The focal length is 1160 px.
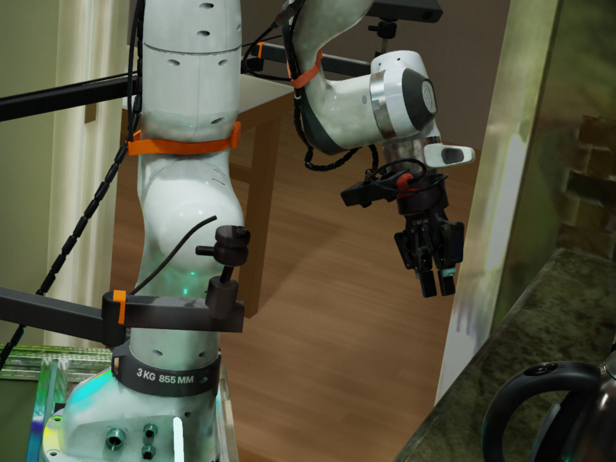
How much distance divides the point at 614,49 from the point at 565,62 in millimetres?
83

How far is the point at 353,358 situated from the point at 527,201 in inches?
61.48

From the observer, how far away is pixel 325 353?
3514 millimetres

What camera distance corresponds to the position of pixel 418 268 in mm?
1703

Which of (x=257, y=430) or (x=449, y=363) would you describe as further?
(x=257, y=430)

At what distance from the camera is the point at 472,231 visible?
2.08m

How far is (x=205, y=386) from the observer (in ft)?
4.63

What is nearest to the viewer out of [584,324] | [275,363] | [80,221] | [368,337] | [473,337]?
[80,221]

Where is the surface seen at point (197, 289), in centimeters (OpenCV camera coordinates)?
(-12.7, 6.6, 132.4)

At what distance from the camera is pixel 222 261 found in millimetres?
1042

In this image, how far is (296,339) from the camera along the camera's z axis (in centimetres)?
357.4

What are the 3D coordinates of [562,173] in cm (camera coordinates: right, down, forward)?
(43.8, -9.9, 198.8)

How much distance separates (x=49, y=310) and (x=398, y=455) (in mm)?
486

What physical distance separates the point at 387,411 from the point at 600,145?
147.4 cm

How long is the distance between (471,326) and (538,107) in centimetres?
43.1

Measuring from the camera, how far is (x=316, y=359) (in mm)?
3471

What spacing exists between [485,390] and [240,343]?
204.2cm

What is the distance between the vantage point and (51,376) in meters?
1.62

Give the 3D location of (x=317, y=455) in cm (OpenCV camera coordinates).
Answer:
(2.6, 57.9, 299.0)

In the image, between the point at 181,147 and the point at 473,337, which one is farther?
the point at 473,337

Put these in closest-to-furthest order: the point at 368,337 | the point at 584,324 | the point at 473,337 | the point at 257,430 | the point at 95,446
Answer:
the point at 95,446
the point at 584,324
the point at 473,337
the point at 257,430
the point at 368,337

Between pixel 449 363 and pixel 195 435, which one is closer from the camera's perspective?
pixel 195 435

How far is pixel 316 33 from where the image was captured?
145.6 cm
